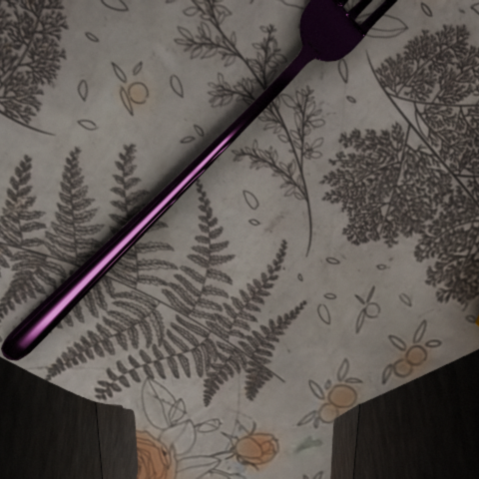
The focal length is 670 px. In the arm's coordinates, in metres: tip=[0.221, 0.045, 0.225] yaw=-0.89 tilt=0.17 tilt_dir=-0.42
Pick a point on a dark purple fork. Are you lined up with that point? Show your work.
Dark purple fork: pixel (323, 33)
Where the gripper would land: (152, 160)
Gap right in the image ≈ 0.063 m
Gap up in the image ≈ 0.046 m
Image right, in the arm's axes = (cos(yaw), sin(yaw)) = (cos(-0.89), sin(-0.89)) = (0.629, -0.777)
Image up, in the arm's axes = (-sin(yaw), cos(yaw)) = (0.777, 0.629)
Move = gap right × image right + gap up × image up = 0.063 × (0.629, -0.777) + 0.046 × (0.777, 0.629) = (0.075, -0.020) m
Goal = tip + move = (0.221, 0.045) + (0.075, -0.020) = (0.296, 0.025) m
Length of the move = √(0.075² + (-0.020)²) = 0.078 m
Lined up (within 0.02 m)? 0.078 ≥ 0.02, so no
